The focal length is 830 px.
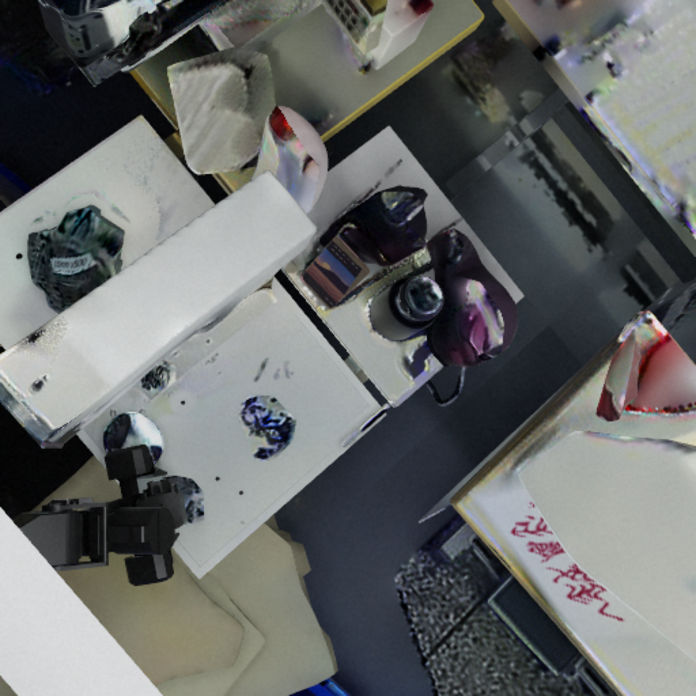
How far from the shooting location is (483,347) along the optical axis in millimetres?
1227

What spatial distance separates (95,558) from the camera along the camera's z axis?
100.0cm

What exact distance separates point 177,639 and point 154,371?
1.563ft

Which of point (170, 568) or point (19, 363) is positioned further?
point (170, 568)

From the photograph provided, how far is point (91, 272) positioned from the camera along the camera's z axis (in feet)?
4.052

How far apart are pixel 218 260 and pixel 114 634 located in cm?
75.4

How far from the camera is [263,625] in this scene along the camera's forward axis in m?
1.513

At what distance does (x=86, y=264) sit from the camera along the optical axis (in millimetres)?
1232

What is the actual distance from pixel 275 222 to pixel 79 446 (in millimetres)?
1187

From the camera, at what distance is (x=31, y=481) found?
1.925 m

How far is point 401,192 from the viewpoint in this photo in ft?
3.908

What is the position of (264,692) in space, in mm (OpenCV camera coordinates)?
(-150, 619, 1500)

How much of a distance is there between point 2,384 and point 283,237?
0.346m

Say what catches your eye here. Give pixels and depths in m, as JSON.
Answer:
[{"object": "black flask", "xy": [401, 328], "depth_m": 1.252}, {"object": "white machine", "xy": [246, 237], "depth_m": 0.953}, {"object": "dark purple bag", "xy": [469, 309], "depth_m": 1.233}]

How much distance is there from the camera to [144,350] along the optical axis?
34.50 inches

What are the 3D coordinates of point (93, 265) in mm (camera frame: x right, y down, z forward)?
(-378, -122, 1238)

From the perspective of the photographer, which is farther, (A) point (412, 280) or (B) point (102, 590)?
(B) point (102, 590)
